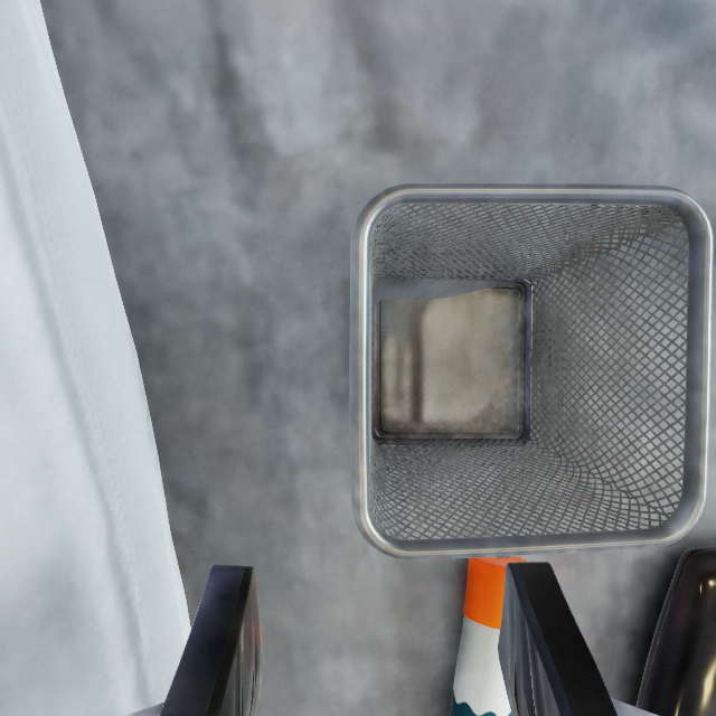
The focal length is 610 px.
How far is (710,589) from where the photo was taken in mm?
265

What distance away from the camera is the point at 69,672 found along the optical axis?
0.366ft

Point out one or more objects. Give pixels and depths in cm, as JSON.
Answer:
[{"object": "grey mesh cup", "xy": [411, 358], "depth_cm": 26.0}]

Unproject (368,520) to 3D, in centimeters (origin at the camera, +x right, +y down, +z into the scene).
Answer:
(0.3, 4.2, 15.8)

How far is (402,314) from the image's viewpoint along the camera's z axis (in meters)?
0.259

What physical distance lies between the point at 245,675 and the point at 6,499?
4.8cm

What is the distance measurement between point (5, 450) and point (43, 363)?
1.6 cm

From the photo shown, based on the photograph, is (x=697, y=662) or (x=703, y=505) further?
(x=697, y=662)

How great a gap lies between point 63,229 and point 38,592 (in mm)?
66

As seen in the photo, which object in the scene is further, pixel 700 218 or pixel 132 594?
pixel 700 218

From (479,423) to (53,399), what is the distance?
19.0 cm

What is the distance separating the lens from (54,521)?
10.7 centimetres

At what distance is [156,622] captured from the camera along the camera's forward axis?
139mm

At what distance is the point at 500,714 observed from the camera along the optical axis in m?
0.246

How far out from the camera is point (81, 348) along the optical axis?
0.119 meters

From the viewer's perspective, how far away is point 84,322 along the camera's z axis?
0.123m

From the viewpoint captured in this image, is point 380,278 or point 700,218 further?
point 380,278

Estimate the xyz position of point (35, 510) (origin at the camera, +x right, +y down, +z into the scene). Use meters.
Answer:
(-0.055, 0.026, 0.104)
